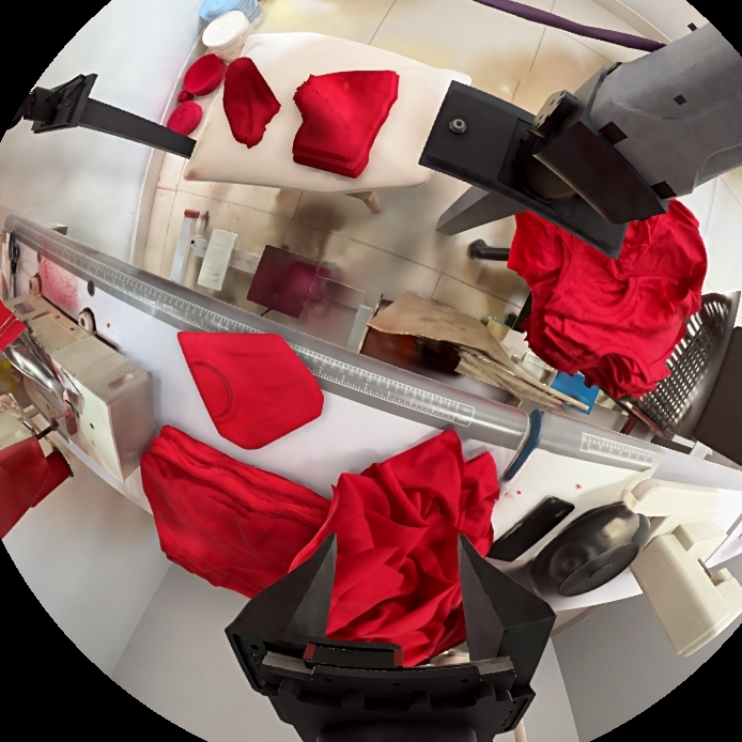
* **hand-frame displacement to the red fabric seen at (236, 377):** 7.2 inches to the left; 3.6 inches up; 6.4 inches forward
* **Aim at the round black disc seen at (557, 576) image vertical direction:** down
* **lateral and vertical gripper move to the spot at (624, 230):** 9.4 inches to the right; 9.6 inches up
